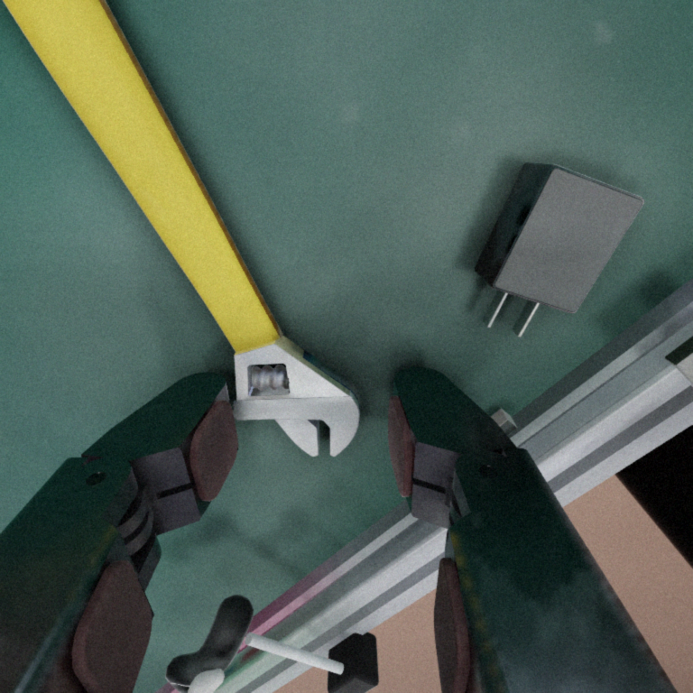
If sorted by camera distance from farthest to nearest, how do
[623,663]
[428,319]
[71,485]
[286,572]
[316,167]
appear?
[286,572], [428,319], [316,167], [71,485], [623,663]

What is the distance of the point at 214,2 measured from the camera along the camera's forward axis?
11.4 cm

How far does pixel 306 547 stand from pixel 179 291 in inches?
6.23

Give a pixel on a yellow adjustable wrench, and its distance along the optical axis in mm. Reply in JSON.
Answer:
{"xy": [93, 56], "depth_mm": 113}

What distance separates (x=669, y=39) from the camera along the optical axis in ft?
0.388

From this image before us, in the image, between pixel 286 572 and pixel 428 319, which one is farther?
pixel 286 572

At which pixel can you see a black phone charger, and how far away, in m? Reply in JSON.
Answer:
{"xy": [544, 205], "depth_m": 0.119}

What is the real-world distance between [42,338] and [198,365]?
64mm

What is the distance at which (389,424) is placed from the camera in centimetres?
15.5

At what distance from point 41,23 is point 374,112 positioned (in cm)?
9.7

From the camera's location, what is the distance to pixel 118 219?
5.60 inches

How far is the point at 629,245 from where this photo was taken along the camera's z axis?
0.146 meters

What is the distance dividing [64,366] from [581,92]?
221 mm

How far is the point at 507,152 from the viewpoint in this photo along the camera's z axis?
0.132m

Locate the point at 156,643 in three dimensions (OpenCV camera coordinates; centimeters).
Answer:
(-13.0, 20.4, 26.9)

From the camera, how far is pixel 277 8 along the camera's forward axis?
0.378 ft

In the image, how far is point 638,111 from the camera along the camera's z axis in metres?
0.127

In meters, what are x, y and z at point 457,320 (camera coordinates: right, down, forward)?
(0.045, -0.010, 0.160)

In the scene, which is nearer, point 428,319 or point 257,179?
point 257,179
